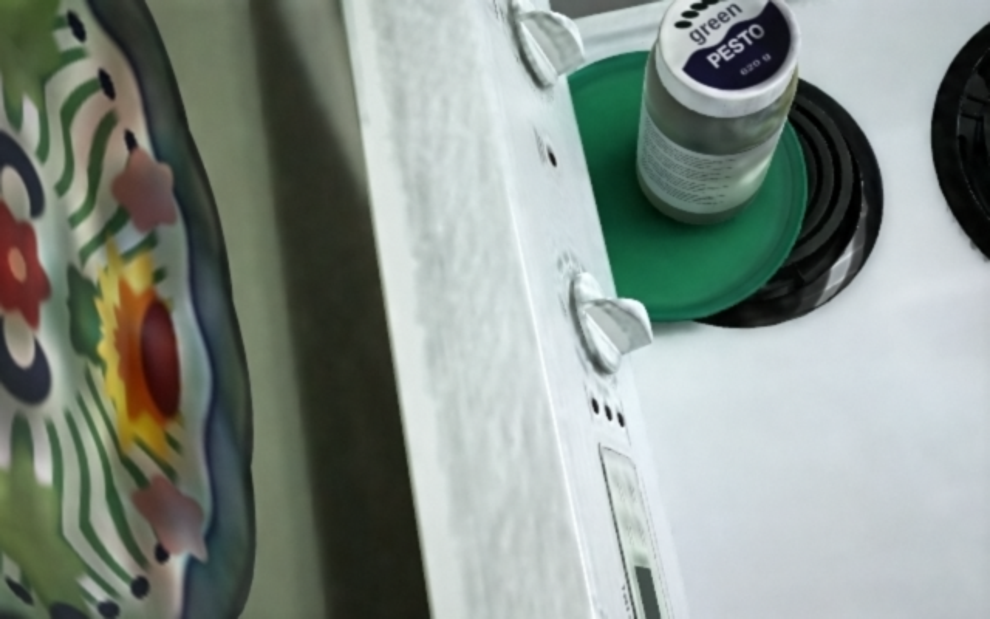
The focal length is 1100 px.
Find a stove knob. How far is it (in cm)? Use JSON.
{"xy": [551, 58], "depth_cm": 57.7}
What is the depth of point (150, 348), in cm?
29.8
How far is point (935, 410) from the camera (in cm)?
67.7
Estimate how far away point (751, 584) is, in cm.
64.7
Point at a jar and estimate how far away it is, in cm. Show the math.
Pixel: (704, 174)
Edge pixels: (638, 125), (776, 148)
Size in the image = √((776 - 638)² + (148 - 125)²) = 140 px
Real size ≈ 8.0 cm
Distance = focal length × real size / size in the image = 1100 × 8.0 / 140 = 62.9 cm
